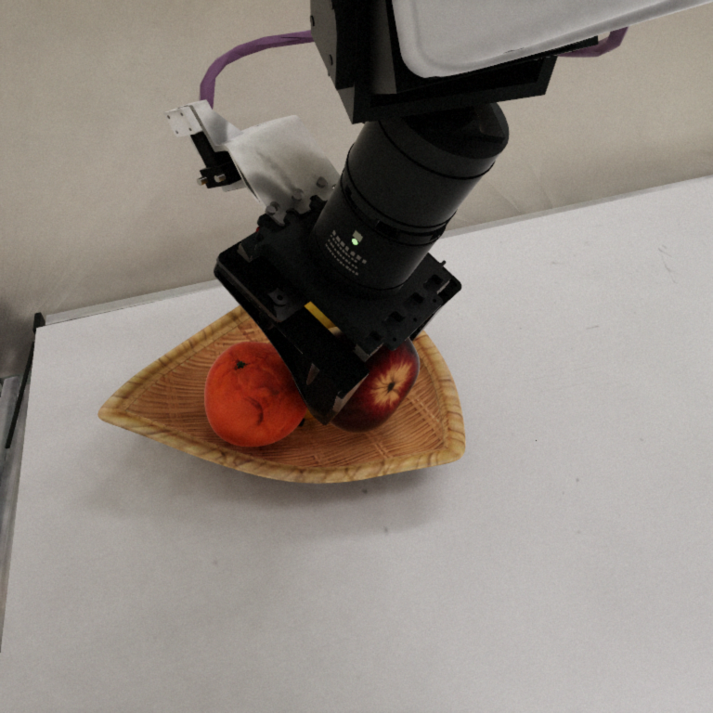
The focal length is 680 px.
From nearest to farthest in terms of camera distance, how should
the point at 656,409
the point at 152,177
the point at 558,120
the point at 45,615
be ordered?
the point at 45,615 < the point at 656,409 < the point at 152,177 < the point at 558,120

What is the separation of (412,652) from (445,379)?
6.92 inches

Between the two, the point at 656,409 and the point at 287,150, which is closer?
the point at 287,150

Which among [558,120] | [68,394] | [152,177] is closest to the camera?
[68,394]

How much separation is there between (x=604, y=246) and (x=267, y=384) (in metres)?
0.402

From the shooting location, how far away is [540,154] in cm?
69.0

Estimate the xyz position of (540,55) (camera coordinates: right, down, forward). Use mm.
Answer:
(58, -95, 213)

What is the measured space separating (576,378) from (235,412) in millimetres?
262

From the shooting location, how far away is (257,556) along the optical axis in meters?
0.410

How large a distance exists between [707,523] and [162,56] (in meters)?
0.514

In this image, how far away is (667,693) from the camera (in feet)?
1.094

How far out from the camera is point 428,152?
27.0 cm

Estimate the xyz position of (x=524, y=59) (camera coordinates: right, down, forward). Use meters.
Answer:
(0.053, -0.093, 0.213)

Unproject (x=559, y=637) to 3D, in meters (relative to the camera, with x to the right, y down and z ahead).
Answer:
(0.108, 0.149, 0.359)

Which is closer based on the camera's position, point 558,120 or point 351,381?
point 351,381

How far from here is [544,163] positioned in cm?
69.8

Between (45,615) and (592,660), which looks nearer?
(592,660)

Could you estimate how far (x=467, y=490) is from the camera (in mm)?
438

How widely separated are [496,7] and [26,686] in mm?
386

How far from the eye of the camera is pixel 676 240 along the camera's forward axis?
652mm

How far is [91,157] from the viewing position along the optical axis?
1.856 feet

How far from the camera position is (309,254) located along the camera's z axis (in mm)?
352

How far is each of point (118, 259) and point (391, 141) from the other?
42.3cm
